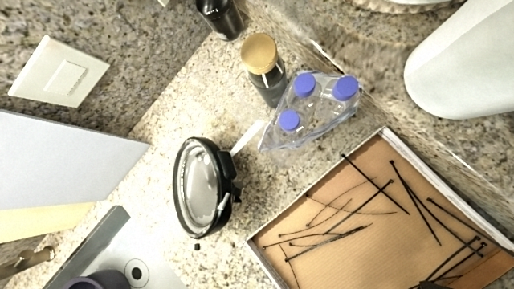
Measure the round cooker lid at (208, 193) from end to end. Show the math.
Physical size ≈ 19.3 cm
Endpoints: (208, 138), (208, 236)
Size in the image = 236 - 138 = 98 px
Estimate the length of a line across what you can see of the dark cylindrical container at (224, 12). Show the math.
Physical size ≈ 7.2 cm
Endpoints: (209, 25), (235, 4)
Size in the image = √((235 - 209)² + (25 - 4)²) = 33 px
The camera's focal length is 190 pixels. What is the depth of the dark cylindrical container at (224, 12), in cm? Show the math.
Distance from the camera = focal length × physical size / size in the image = 190 × 7.2 / 33 = 41.5 cm
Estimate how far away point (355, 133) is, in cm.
44.6
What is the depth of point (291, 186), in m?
0.472
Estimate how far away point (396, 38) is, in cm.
32.9
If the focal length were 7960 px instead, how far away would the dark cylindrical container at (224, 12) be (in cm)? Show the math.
Distance from the camera = focal length × physical size / size in the image = 7960 × 7.2 / 33 = 1736.7 cm
